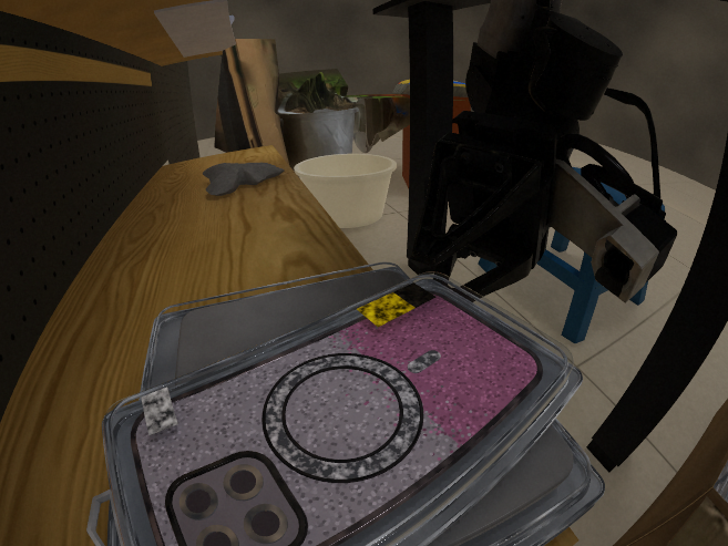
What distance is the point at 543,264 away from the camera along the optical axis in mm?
507

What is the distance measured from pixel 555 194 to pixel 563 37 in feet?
0.34

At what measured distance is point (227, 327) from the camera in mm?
188

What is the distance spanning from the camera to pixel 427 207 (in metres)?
0.17

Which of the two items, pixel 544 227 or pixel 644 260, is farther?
pixel 544 227

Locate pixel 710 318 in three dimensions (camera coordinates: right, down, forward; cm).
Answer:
(27.2, 3.6, 16.6)

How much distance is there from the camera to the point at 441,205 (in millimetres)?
174

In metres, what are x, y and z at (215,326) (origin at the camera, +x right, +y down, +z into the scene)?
(-0.089, 0.032, 0.189)

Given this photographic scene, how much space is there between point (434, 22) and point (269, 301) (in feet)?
1.54

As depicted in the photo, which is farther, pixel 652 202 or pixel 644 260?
pixel 652 202

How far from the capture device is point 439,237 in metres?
0.16

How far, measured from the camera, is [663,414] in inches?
8.28

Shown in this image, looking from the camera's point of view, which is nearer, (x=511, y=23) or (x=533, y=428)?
(x=533, y=428)

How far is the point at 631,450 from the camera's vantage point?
0.800 feet

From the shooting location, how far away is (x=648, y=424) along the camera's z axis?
0.23 meters

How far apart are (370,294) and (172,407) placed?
139 mm

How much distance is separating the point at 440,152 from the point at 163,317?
0.21 m
